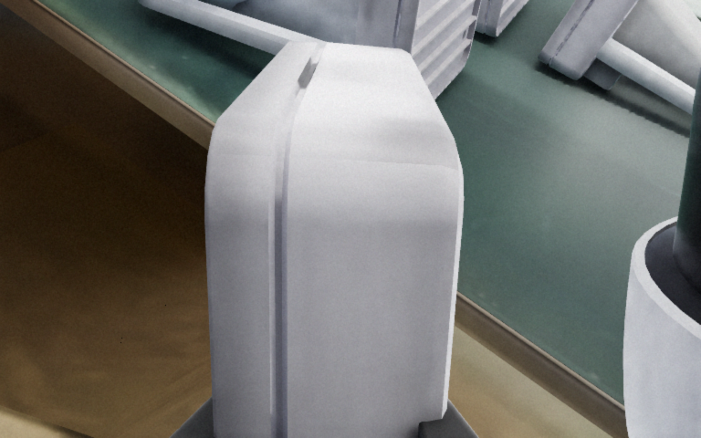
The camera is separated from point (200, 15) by thirty-six centimetres.
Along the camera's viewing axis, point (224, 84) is thirty-five centimetres out.
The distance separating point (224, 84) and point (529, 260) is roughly seventeen centimetres.
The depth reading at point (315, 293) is eight centimetres.
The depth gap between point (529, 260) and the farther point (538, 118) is nine centimetres.
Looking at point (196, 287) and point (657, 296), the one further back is point (196, 287).
